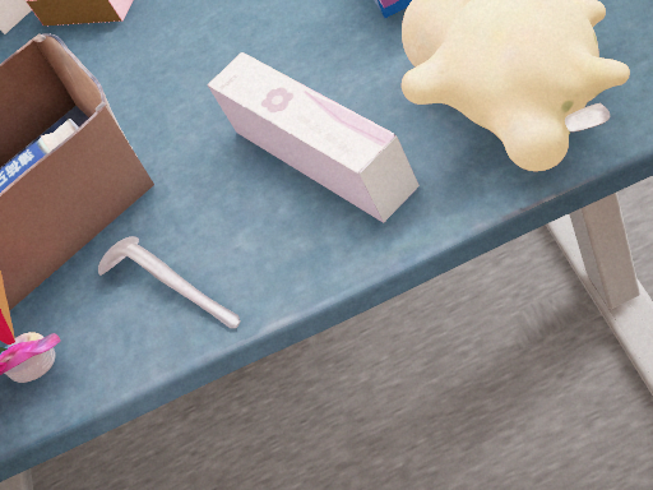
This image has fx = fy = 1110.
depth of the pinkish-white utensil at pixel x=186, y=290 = 908 millimetres.
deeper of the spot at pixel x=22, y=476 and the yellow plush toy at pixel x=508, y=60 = The spot at pixel x=22, y=476.
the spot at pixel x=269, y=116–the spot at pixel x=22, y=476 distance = 1100 millimetres.
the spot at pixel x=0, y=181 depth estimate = 987 millimetres.
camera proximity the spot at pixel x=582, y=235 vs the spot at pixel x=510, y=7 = The spot at pixel x=510, y=7.
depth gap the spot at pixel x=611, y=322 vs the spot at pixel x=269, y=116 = 678 millimetres.
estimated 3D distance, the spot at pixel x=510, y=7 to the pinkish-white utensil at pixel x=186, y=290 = 340 millimetres.
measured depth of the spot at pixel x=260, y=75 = 949 millimetres.
